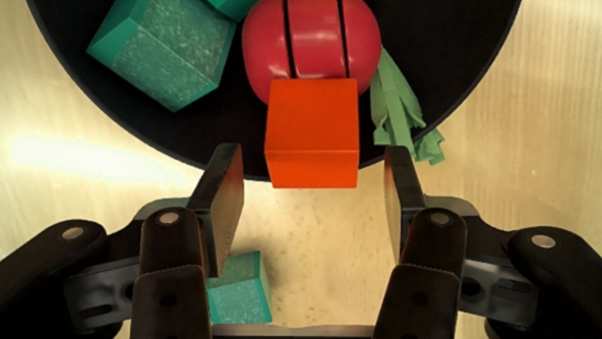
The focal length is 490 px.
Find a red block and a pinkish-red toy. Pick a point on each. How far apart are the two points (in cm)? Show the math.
Red block: at (327, 114), depth ≈ 17.3 cm
Pinkish-red toy: at (264, 34), depth ≈ 18.3 cm
Difference across the image ≈ 3.9 cm
Depth difference = 18.3 - 17.3 = 1.0 cm
Distance = sqrt(difference across the image^2 + depth difference^2) = sqrt(3.9^2 + 1.0^2) = 4.0 cm
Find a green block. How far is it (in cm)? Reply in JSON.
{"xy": [162, 51], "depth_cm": 16.8}
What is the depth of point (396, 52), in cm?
22.4
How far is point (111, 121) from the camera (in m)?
0.242
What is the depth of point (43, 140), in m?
0.241
